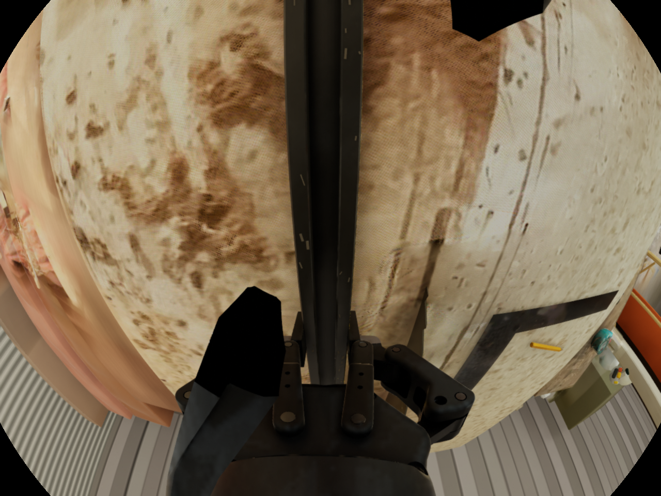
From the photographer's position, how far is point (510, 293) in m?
0.191

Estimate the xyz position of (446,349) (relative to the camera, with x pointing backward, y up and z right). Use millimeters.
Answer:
(-233, -104, 119)

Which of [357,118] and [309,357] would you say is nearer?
[357,118]

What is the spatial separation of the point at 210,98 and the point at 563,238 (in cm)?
28.0

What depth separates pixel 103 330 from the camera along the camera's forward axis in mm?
805

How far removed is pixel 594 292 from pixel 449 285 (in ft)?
0.801

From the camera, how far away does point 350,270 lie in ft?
0.420

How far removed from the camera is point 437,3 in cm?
8.2

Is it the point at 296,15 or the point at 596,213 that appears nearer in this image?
the point at 296,15

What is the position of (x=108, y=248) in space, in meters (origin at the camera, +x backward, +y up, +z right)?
(-0.168, -0.001, -0.197)

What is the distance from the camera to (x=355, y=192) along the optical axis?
10.5 cm

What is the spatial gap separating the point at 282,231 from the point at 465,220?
11.9 cm

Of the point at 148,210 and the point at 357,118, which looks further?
the point at 148,210

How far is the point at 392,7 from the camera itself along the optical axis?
86mm

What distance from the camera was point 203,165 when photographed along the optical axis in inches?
5.30

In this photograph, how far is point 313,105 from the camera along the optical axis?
3.71 inches

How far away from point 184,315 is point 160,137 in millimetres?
160

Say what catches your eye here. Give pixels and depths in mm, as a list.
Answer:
- circular saw blade (418, 346): 182 mm
- teal tape measure (599, 341): 395 mm
